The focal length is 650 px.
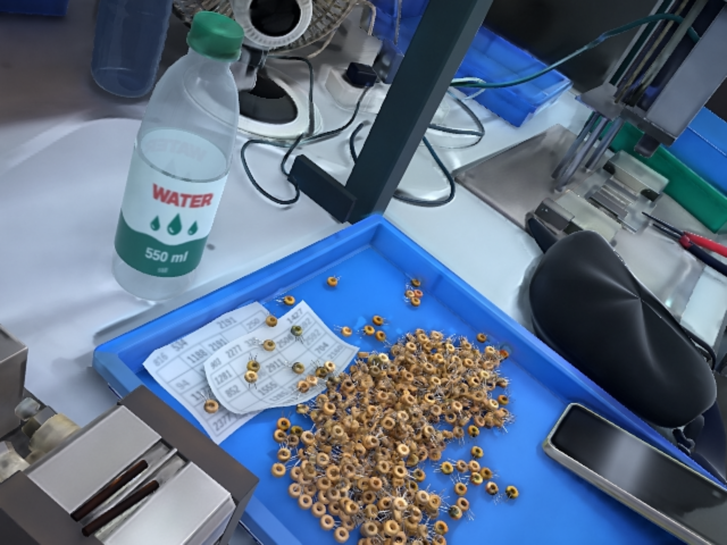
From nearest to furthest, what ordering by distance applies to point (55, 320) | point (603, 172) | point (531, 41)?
1. point (55, 320)
2. point (603, 172)
3. point (531, 41)

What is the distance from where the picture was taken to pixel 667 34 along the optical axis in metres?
0.91

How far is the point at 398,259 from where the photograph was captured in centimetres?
67.3

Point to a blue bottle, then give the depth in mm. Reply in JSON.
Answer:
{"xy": [126, 58], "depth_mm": 684}

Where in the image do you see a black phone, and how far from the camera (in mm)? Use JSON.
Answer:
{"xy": [579, 429], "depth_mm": 579}

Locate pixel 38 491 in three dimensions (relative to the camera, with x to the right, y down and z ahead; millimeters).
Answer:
(-129, 87, 259)

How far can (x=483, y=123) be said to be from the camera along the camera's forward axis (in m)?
1.09

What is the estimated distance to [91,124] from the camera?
25.98 inches

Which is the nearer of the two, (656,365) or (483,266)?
(656,365)

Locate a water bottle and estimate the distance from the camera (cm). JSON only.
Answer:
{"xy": [172, 240], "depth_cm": 47.0}

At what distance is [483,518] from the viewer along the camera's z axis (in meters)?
0.48

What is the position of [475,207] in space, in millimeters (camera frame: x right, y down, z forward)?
(146, -85, 855)

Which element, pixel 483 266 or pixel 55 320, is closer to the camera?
pixel 55 320

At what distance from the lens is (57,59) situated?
0.72 m

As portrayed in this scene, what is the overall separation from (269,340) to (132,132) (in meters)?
0.30

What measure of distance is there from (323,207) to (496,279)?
0.700ft

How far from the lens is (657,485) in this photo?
542mm

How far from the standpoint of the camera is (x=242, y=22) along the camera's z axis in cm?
69.0

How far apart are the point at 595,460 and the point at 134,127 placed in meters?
0.55

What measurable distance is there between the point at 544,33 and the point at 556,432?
1.11 meters
